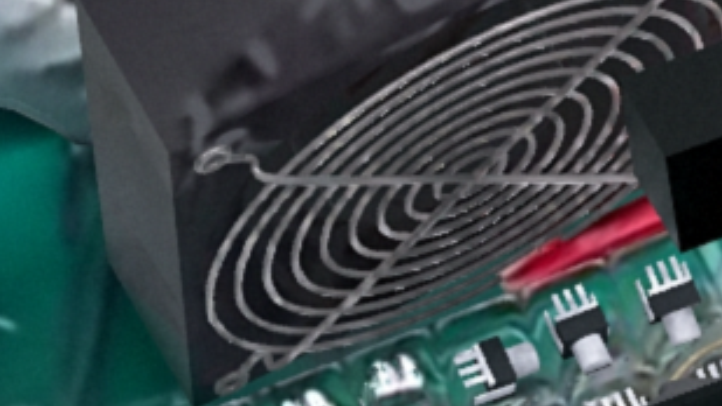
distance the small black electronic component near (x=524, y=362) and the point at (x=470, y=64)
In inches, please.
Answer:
~3.1 in
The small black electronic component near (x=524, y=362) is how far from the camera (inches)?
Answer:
~45.4 in
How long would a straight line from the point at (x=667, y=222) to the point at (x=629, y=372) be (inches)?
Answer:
~5.5 in
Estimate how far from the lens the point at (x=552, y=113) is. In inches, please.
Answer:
~43.8 in
